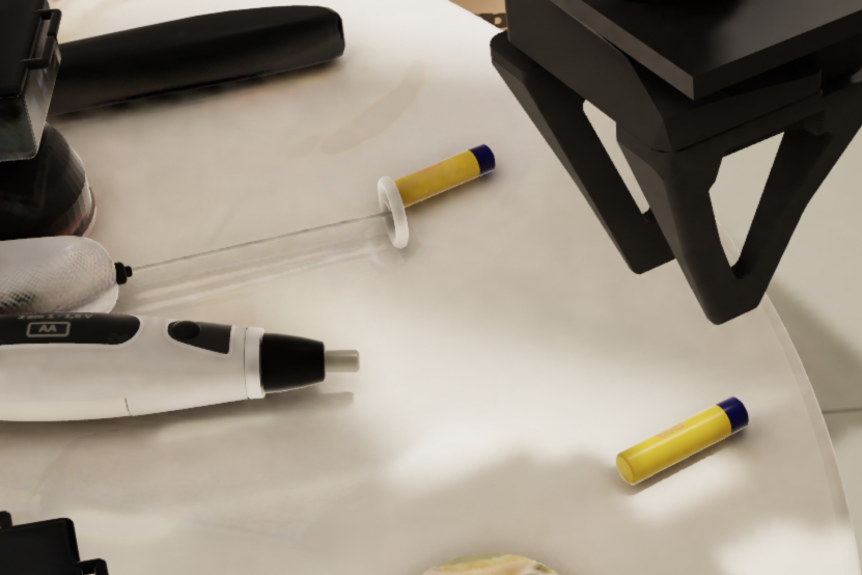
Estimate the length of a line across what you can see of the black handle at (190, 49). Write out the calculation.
Actual size ≈ 2.7 cm
Opposite edges: (185, 17), (198, 88)
Apparent size = √((198 − 185)² + (88 − 17)²) = 72 px
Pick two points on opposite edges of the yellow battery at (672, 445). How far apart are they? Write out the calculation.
Actual size ≈ 4.2 cm
Opposite edges: (619, 472), (745, 408)
Apparent size = √((745 − 619)² + (472 − 408)²) = 141 px
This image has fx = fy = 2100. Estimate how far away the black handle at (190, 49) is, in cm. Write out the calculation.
Depth = focal length × actual size ÷ apparent size = 2100 × 2.7 ÷ 72 = 78.8 cm
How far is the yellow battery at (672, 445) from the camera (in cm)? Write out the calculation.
Depth = focal length × actual size ÷ apparent size = 2100 × 4.2 ÷ 141 = 62.6 cm
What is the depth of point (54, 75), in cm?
68.3
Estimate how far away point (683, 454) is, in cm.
59.1
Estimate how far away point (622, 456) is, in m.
0.58
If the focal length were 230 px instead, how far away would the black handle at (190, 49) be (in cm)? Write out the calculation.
Depth = focal length × actual size ÷ apparent size = 230 × 2.7 ÷ 72 = 8.6 cm
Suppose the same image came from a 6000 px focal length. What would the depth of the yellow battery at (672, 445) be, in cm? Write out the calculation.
Depth = focal length × actual size ÷ apparent size = 6000 × 4.2 ÷ 141 = 178.7 cm
